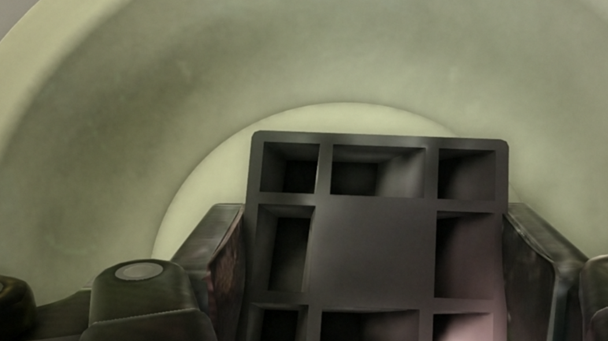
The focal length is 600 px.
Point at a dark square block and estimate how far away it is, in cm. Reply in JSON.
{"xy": [389, 240], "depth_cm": 11.0}
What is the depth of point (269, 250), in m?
0.12
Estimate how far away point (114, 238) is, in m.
0.13
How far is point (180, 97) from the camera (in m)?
0.14
